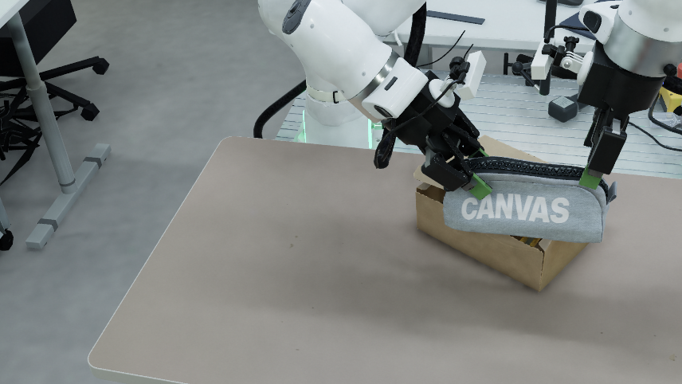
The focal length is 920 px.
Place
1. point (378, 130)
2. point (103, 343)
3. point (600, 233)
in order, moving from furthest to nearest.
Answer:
point (378, 130), point (103, 343), point (600, 233)

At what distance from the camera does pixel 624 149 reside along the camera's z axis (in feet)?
6.205

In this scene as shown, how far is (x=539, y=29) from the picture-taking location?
6.866 feet

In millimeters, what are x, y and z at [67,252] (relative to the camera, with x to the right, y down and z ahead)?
(-871, 191, 2916)

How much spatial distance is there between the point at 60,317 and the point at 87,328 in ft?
0.338

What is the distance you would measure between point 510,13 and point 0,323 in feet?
5.556

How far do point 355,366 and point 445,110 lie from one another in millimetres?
395

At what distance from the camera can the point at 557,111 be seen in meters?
1.964

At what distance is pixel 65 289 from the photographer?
109.45 inches

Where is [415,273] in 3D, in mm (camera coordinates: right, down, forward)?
(118, 129, 1456)

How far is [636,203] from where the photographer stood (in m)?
1.548

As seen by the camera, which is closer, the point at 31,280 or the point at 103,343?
the point at 103,343

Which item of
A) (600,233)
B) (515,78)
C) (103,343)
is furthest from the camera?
(515,78)

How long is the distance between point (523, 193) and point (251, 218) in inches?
21.26

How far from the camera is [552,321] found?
4.449ft

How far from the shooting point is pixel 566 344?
4.330ft

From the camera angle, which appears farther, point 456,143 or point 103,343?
point 103,343

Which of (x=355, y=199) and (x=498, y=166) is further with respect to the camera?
(x=355, y=199)

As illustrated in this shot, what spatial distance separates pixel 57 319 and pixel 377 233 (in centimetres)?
148.0

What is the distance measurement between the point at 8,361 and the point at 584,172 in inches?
76.48

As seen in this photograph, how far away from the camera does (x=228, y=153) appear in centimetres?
175.1

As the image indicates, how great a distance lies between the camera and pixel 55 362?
100.36 inches

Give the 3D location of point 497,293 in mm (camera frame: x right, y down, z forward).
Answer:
(239, 155, 1409)
